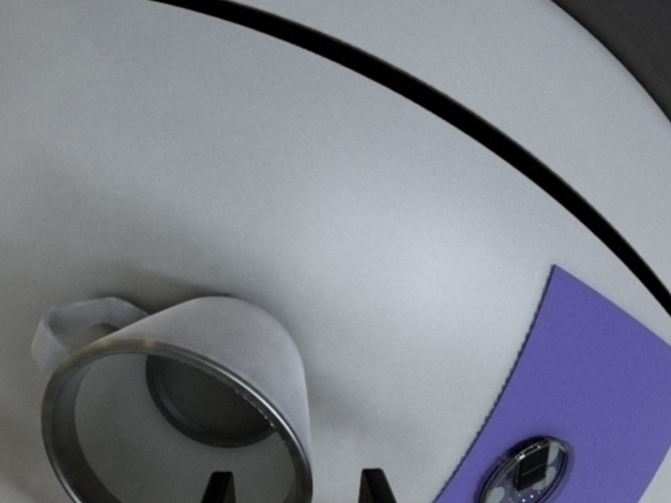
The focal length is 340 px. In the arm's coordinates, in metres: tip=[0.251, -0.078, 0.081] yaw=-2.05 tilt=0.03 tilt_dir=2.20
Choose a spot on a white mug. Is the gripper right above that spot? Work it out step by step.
White mug: pixel (178, 418)
Where the gripper would land: (297, 393)
Error right in the image ≈ -0.064 m
Error up in the image ≈ -0.015 m
Image right, in the arm's axes = (cos(yaw), sin(yaw)) = (cos(-2.05), sin(-2.05)) = (-0.461, -0.887)
Image up, in the arm's axes = (-sin(yaw), cos(yaw)) = (0.887, -0.461)
Move = error right × image right + error up × image up = -0.064 × (-0.461, -0.887) + (-0.015) × (0.887, -0.461) = (0.016, 0.064) m
Target = tip + move = (0.251, -0.078) + (0.016, 0.064) = (0.267, -0.014) m
Length of the move = √(0.016² + 0.064²) = 0.066 m
Lined up (within 0.02 m)? 0.066 ≥ 0.02, so no
